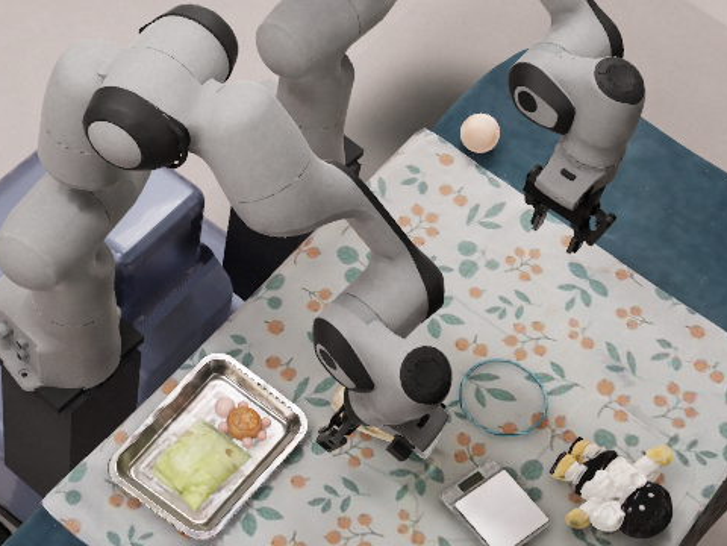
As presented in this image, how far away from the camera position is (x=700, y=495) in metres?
2.515

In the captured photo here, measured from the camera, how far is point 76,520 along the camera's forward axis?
2.347 m

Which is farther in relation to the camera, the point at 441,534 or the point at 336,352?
the point at 441,534

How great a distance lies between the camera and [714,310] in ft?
8.901

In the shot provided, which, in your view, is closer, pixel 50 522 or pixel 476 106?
pixel 50 522

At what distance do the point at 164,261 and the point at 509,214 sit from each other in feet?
1.800

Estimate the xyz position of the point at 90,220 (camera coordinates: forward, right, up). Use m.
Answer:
(2.169, -0.339, 0.065)

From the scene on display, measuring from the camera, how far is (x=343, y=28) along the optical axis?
7.966ft

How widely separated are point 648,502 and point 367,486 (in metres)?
0.393

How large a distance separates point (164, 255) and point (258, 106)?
2.640 ft

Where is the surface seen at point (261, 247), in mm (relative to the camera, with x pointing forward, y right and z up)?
(2850, -167, 41)

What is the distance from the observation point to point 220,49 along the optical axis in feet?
6.417

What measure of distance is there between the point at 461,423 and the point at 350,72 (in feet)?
1.770

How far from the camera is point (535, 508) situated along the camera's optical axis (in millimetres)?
2442

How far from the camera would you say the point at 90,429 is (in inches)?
100.11

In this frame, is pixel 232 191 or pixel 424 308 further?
pixel 424 308

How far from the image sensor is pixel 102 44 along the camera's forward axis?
1.989m
